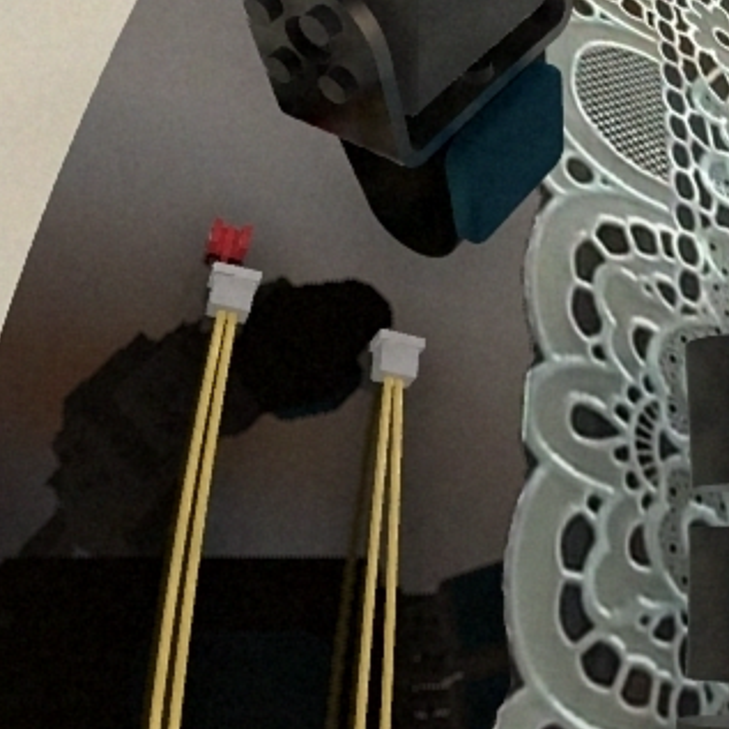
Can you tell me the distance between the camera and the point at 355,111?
0.09 m

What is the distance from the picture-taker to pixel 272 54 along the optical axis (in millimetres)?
89

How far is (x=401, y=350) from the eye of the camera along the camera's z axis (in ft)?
0.44

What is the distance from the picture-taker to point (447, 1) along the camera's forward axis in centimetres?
8.2

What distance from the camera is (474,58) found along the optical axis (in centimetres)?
9.6

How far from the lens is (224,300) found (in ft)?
0.42
